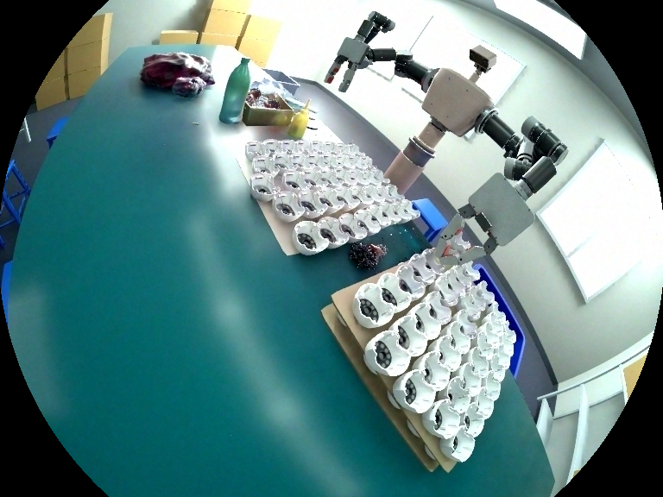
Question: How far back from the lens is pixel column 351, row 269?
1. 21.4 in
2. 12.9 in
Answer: 1. 21.4 in

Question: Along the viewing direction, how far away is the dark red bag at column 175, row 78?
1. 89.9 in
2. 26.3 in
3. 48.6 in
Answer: 2. 26.3 in

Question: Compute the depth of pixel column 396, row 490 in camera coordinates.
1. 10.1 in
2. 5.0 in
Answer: 1. 10.1 in

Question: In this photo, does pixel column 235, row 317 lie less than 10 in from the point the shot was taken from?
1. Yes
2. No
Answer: 2. No

